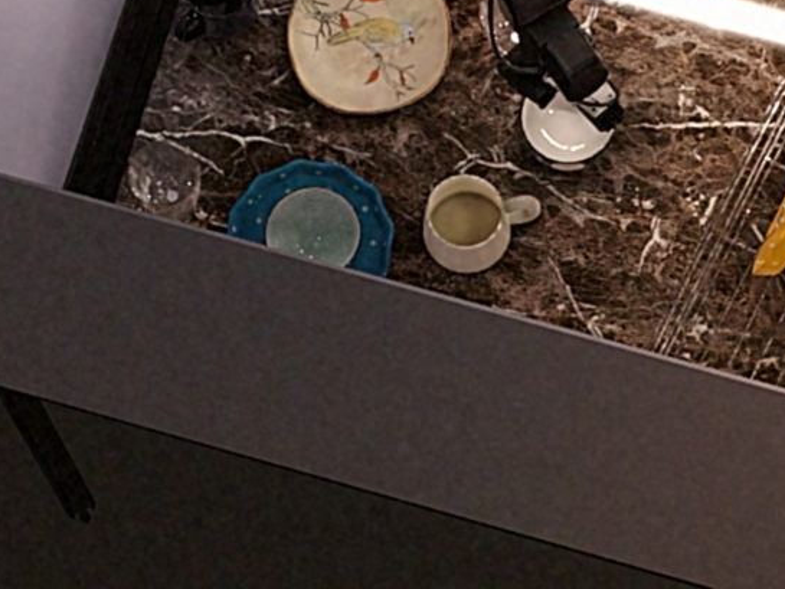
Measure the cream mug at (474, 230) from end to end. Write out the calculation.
True size ≈ 11.0 cm
Edges: (460, 271), (491, 185)
Apparent size = √((491 − 460)² + (271 − 185)²) = 91 px
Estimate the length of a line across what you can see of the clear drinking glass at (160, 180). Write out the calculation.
True size ≈ 8.5 cm
Edges: (129, 180), (200, 180)
Apparent size = 200 − 129 = 71 px
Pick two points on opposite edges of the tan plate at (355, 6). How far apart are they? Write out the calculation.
True size ≈ 19.5 cm
Edges: (286, 36), (450, 36)
Apparent size = 450 − 286 = 164 px
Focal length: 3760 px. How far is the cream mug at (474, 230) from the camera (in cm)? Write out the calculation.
Distance = focal length × true size / apparent size = 3760 × 11.0 / 91 = 454.5 cm
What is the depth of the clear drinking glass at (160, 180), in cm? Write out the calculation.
Distance = focal length × true size / apparent size = 3760 × 8.5 / 71 = 450.1 cm
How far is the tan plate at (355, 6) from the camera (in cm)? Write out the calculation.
Distance = focal length × true size / apparent size = 3760 × 19.5 / 164 = 447.1 cm
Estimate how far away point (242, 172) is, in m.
4.466
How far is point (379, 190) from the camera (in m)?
4.448
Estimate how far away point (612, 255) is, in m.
4.404
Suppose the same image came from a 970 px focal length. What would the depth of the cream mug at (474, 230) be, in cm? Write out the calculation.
Distance = focal length × true size / apparent size = 970 × 11.0 / 91 = 117.3 cm
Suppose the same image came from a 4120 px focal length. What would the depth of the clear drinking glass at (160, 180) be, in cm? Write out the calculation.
Distance = focal length × true size / apparent size = 4120 × 8.5 / 71 = 493.2 cm
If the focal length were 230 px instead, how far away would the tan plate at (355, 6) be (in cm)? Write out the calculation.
Distance = focal length × true size / apparent size = 230 × 19.5 / 164 = 27.3 cm
